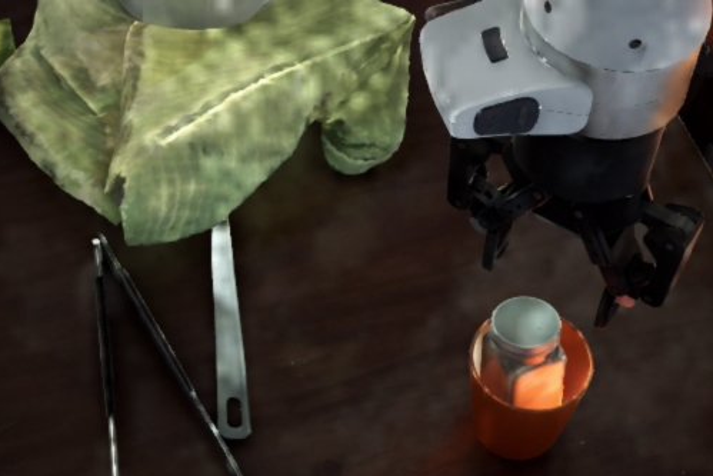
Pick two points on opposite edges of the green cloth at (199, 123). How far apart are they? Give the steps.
Real span: about 29.5 cm
Edge pixels: (2, 123), (405, 123)
Span in pixels = 405 - 2 = 403 px
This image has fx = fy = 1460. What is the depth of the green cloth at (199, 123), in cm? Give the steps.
Distance = focal length * real span / span in pixels = 1460 * 29.5 / 403 = 106.9 cm
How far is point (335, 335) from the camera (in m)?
1.010
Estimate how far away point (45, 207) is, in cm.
106.9
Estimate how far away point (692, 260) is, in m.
1.056
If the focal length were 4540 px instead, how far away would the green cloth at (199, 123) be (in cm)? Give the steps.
Distance = focal length * real span / span in pixels = 4540 * 29.5 / 403 = 332.3 cm
